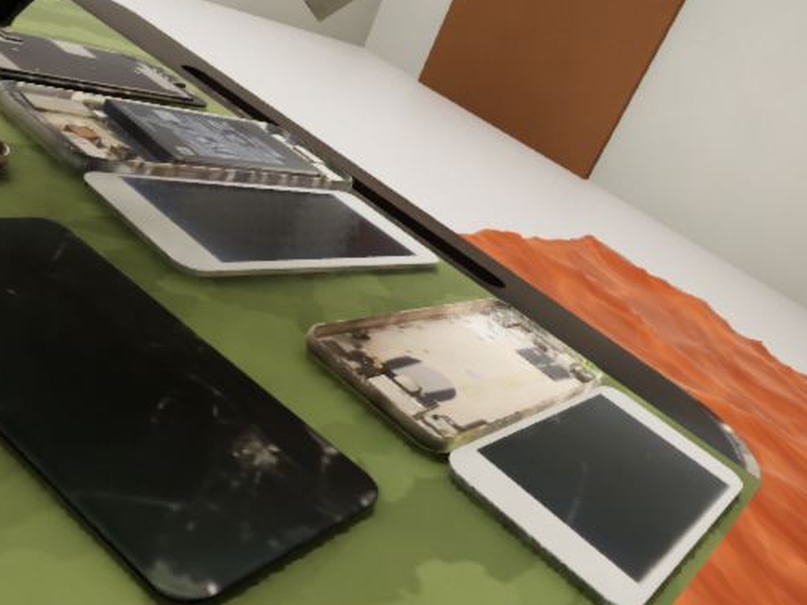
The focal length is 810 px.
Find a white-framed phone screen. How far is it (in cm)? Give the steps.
Location: (604, 528)
Endpoints: (526, 419), (686, 554)
Size in the image = sqrt((686 - 526)**2 + (554 - 419)**2) = 209 px
Real size ~ 6.9 cm
Distance from the camera = focal length * real size / size in the image = 810 * 6.9 / 209 = 26.7 cm
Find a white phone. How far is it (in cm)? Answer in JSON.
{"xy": [228, 223], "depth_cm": 32.5}
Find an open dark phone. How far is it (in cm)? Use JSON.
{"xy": [165, 130], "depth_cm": 37.2}
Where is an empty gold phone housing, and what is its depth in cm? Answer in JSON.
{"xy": [522, 368], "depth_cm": 33.4}
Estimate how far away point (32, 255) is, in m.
0.241
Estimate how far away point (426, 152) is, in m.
2.206
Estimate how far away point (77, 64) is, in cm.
41.9
